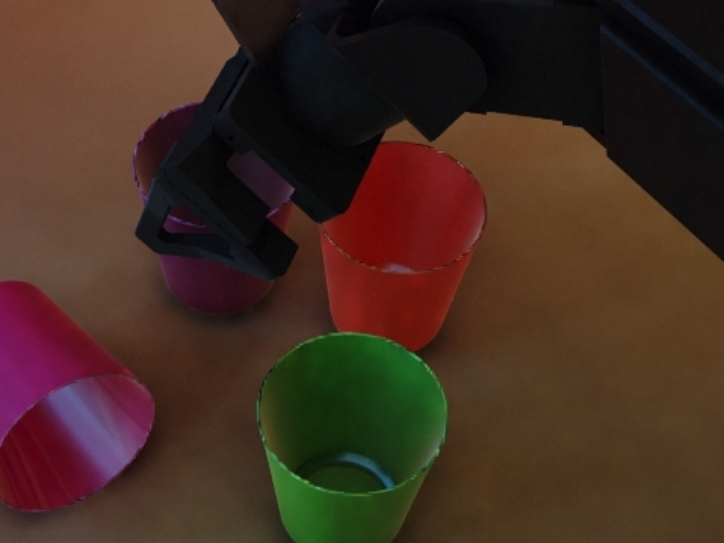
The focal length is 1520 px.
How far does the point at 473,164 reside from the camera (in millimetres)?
821

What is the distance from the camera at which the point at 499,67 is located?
54.6 cm

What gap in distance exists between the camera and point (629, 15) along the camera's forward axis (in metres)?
0.492

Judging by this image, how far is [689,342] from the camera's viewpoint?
0.759 meters

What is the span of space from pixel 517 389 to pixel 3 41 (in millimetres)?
354

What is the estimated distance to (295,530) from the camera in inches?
25.90

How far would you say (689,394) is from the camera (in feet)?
2.428

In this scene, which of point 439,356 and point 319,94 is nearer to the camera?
point 319,94

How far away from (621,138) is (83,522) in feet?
1.003

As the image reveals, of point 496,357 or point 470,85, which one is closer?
point 470,85

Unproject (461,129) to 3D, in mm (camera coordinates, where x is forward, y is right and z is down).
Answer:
(836, 55, -78)

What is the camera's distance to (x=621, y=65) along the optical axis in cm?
49.8

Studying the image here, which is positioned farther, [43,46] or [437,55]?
[43,46]

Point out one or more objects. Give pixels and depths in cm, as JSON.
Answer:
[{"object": "green plastic cup", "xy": [362, 433], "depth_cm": 68.9}, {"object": "pink plastic cup", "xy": [11, 397], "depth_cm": 63.2}]

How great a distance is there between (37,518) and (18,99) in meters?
0.257

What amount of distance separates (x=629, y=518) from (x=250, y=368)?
0.628ft

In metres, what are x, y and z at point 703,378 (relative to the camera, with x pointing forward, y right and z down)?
(0.746, 0.167, 0.053)

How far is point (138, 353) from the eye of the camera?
0.733 meters
